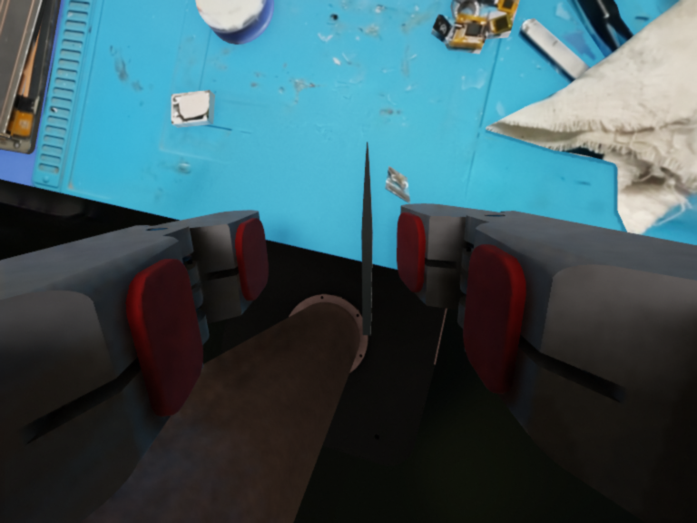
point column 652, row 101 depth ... 15 cm.
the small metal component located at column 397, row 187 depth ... 18 cm.
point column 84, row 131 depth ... 21 cm.
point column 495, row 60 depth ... 17 cm.
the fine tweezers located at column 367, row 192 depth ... 18 cm.
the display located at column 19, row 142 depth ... 22 cm.
